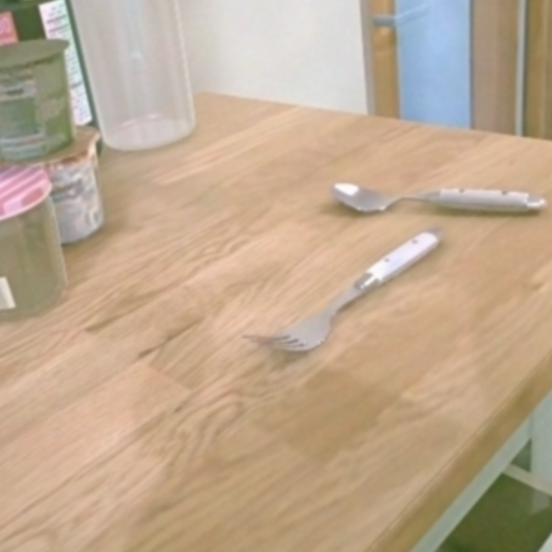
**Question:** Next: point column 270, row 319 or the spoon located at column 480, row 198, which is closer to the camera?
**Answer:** Checking point column 270, row 319 against the spoon located at column 480, row 198, the one with less depth is point column 270, row 319.

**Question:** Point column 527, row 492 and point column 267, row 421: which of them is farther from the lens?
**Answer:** Given point column 527, row 492 and point column 267, row 421, the farther one from the lens is point column 527, row 492.

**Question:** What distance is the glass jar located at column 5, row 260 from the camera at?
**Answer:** The range from the camera to the glass jar located at column 5, row 260 is 50.0 cm.

